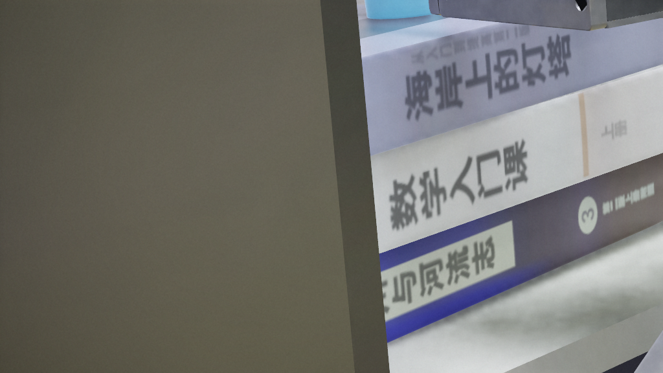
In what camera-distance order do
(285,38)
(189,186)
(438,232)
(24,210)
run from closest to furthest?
(285,38) < (189,186) < (24,210) < (438,232)

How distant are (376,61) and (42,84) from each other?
11.4 cm

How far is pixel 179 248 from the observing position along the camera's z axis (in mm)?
626

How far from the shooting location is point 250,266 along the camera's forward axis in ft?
1.988

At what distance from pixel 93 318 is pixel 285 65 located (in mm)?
128

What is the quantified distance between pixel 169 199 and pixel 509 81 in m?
0.179

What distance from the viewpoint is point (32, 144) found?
2.175 ft

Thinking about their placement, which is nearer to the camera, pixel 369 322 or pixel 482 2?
pixel 369 322

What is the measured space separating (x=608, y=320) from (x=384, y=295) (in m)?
0.082

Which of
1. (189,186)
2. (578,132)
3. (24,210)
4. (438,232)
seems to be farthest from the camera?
(578,132)

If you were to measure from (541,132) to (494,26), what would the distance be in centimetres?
5.1

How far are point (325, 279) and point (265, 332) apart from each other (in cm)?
3.3

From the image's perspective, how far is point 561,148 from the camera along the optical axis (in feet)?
2.570

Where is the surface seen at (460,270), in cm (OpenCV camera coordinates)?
(4.8, 3.1, 75.6)

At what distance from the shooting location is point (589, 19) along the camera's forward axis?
0.591 metres

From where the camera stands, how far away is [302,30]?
573mm

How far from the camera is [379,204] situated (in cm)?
69.9

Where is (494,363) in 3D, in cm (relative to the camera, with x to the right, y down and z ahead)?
(5.5, 6.0, 68.8)

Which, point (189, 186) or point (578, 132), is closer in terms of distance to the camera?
point (189, 186)

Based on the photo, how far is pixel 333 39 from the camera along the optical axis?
572 mm

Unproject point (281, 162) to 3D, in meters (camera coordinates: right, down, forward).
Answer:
(-0.014, -0.007, 0.589)

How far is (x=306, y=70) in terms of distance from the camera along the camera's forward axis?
575mm
